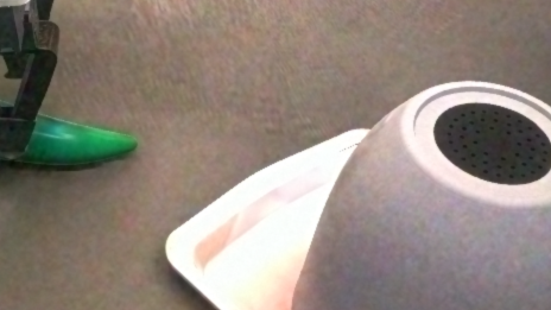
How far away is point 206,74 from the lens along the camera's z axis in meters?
0.71

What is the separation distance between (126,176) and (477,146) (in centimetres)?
19.3

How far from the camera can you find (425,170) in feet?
1.65

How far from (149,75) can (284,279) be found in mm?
155

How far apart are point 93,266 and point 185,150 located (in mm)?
93

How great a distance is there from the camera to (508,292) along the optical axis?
0.50 m

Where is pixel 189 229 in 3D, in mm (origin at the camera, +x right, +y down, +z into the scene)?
(-39, 34, 604)

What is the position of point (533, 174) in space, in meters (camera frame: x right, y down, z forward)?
(0.099, 0.007, 0.514)

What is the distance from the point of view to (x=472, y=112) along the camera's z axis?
53.6 centimetres

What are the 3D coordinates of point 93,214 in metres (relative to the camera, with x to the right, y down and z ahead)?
(-0.084, 0.027, 0.618)

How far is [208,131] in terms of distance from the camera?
26.60 inches

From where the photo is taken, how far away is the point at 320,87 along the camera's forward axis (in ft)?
2.35

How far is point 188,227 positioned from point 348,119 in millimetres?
133

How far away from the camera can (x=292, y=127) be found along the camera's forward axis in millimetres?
688

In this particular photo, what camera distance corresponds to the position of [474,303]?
504 mm

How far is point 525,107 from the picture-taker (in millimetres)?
543

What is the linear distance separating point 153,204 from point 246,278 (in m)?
0.06
